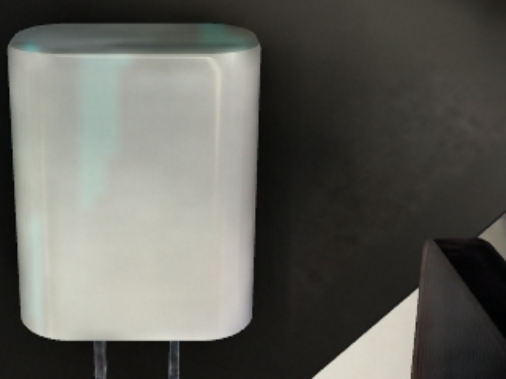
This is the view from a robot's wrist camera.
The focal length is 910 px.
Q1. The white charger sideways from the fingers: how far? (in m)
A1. left 0.001

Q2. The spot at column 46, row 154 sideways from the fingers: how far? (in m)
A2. left 0.015

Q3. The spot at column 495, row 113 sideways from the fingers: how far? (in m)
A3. right 0.061

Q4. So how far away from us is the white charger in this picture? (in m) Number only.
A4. 0.137

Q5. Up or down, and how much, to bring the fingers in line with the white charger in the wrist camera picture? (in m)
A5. up 0.005

